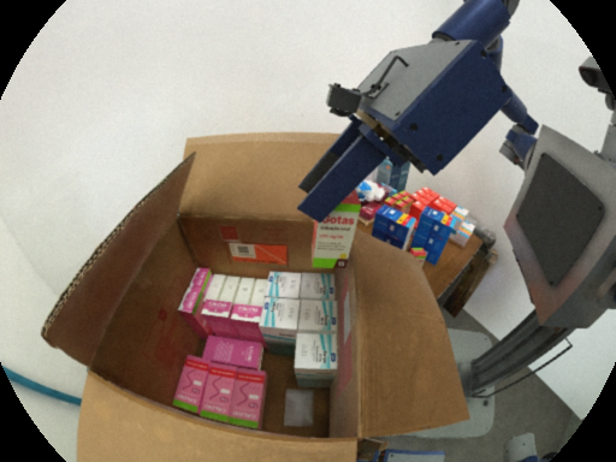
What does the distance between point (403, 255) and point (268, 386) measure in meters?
0.36

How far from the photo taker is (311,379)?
0.34 metres

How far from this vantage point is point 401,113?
0.359ft

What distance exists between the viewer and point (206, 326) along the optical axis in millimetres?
432

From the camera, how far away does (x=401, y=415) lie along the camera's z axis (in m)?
0.16

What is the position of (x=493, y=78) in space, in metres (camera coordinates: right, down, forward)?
(0.110, -0.090, 0.083)

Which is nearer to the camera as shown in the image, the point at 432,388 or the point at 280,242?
the point at 432,388

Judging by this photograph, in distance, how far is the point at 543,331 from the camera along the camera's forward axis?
0.38 meters

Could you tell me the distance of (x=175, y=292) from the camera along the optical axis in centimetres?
37.0

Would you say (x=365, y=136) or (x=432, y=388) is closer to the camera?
(x=365, y=136)

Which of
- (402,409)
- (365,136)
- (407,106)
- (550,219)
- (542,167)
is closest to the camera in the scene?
(407,106)

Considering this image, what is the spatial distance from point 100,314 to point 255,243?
284 millimetres

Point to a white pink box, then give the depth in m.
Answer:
(234,283), 0.462 m

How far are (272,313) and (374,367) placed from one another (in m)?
0.22

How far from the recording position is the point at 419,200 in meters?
0.79

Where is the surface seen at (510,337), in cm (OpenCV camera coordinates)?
(69.6, 36.6, 51.3)

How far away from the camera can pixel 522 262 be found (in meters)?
0.32

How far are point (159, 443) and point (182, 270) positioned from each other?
12.85 inches

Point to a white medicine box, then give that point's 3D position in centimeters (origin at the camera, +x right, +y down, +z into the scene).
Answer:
[315, 361], at (1.2, 19.5, 30.7)
